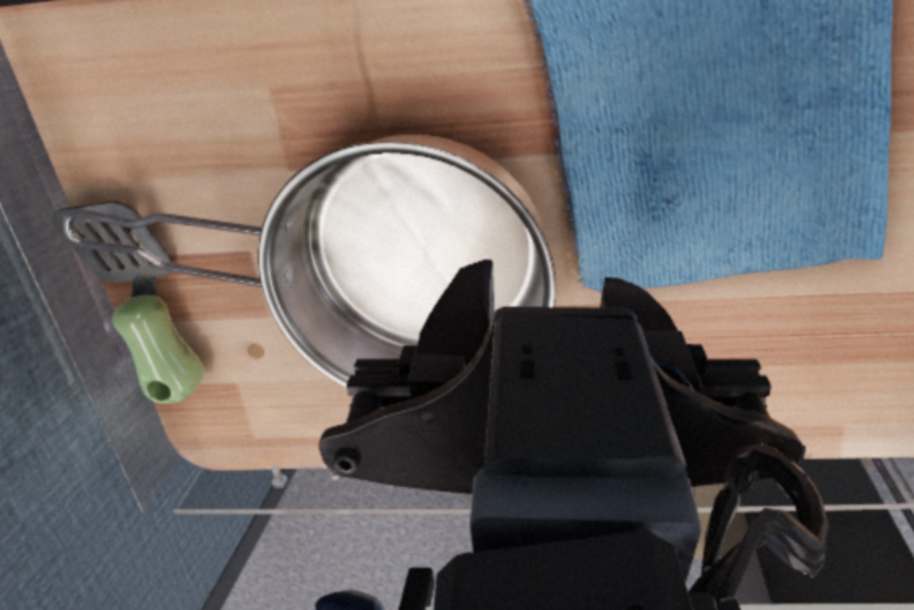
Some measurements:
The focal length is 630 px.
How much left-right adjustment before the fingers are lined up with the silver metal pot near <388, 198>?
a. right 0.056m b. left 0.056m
b
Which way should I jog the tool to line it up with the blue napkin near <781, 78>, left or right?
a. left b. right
b
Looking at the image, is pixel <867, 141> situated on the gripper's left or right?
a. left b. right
b
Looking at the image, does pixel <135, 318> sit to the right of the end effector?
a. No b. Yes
a
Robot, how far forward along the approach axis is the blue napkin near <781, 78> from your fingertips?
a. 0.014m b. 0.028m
b
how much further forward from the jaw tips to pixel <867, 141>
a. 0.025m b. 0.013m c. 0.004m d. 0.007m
a
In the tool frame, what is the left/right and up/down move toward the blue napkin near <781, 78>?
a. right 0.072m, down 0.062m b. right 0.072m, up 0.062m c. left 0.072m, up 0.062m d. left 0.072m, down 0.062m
b
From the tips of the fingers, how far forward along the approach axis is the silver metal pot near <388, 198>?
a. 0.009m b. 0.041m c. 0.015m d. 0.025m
b
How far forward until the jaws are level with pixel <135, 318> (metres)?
0.032m
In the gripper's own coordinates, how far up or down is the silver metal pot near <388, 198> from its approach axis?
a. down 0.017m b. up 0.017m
b
